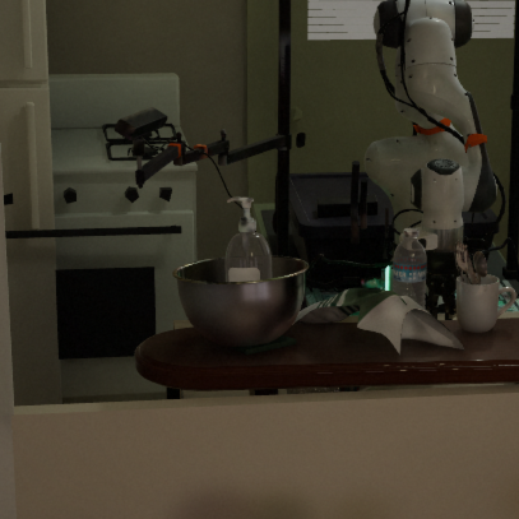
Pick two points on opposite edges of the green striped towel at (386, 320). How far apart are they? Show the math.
Physical size ≈ 27.3 cm
Opposite edges: (318, 302), (457, 339)
Size in pixels = √((457 − 318)² + (339 − 302)²) = 144 px
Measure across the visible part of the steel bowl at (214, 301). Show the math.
Physical size ≈ 22.7 cm
Opposite edges: (181, 304), (303, 298)
Size in pixels = √((303 − 181)² + (304 − 298)²) = 122 px
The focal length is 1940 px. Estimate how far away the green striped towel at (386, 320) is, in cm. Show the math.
Depth = focal length × physical size / size in pixels = 1940 × 27.3 / 144 = 367.8 cm
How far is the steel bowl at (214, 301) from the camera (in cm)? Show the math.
Depth = focal length × physical size / size in pixels = 1940 × 22.7 / 122 = 361.0 cm
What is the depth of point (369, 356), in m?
3.614
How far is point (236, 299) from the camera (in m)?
3.540
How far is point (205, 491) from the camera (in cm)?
355.2
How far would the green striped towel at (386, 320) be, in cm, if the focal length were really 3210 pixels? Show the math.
Depth = focal length × physical size / size in pixels = 3210 × 27.3 / 144 = 608.6 cm
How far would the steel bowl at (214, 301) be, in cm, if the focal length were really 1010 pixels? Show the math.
Depth = focal length × physical size / size in pixels = 1010 × 22.7 / 122 = 187.9 cm
